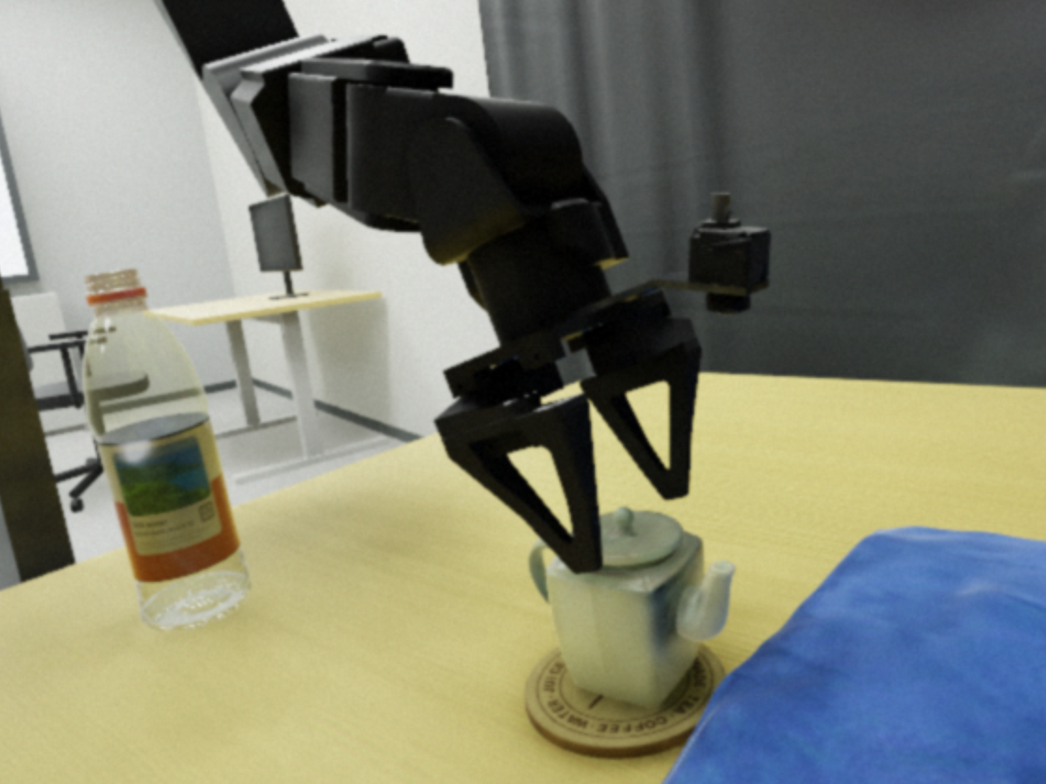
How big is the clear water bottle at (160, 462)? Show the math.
Physical size ≈ 21.8 cm
Edges: (112, 271), (201, 626)
Apparent size = √((201 − 112)² + (626 − 271)²) = 366 px
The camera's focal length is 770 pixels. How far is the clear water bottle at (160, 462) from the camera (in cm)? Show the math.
Depth = focal length × physical size ÷ apparent size = 770 × 21.8 ÷ 366 = 45.9 cm
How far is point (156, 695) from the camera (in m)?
0.404
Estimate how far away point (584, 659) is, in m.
0.346
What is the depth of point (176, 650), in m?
0.448
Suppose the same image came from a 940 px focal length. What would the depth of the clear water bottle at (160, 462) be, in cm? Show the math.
Depth = focal length × physical size ÷ apparent size = 940 × 21.8 ÷ 366 = 56.0 cm
